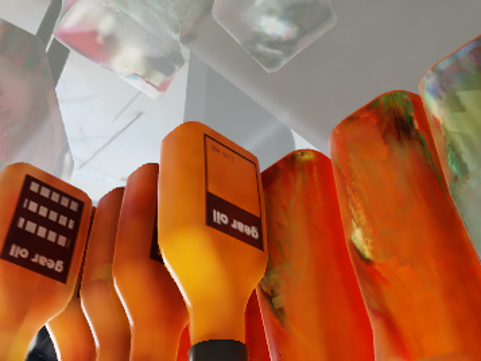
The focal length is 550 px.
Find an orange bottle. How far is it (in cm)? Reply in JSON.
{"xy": [38, 225], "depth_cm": 29.5}
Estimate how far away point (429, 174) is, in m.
0.232
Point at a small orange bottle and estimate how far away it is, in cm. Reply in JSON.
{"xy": [204, 221], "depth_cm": 24.8}
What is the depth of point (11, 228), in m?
0.283
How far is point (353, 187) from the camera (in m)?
0.252
